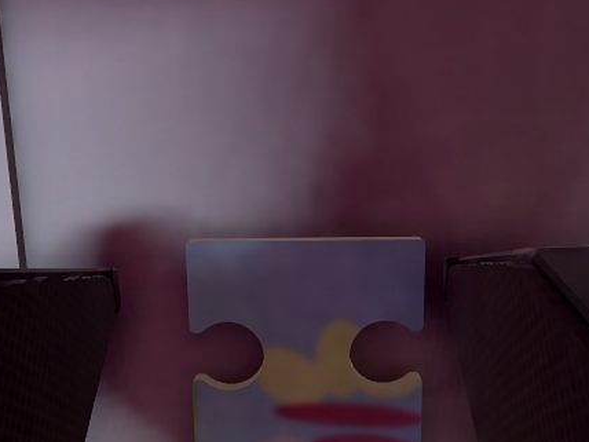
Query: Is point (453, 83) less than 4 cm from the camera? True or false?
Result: false
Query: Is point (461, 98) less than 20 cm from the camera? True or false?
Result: true
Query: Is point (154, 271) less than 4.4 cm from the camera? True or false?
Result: false
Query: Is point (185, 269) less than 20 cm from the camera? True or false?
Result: true
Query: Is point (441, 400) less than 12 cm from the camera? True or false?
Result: true
